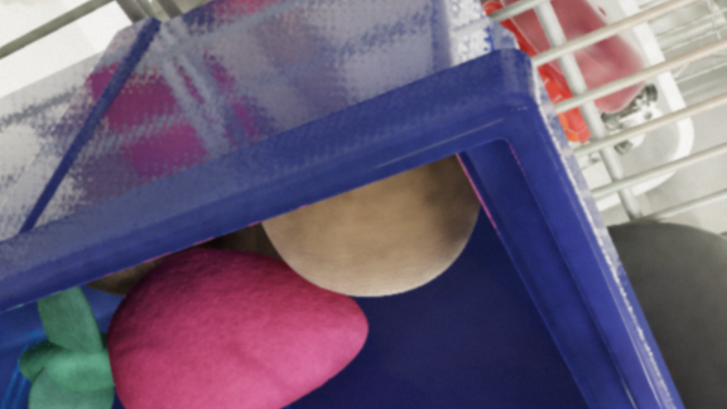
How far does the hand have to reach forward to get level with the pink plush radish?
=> 134 mm.
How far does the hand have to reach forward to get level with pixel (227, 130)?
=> 92 mm.
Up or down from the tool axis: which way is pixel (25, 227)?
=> Down.
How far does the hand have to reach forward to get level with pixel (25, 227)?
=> 94 mm.
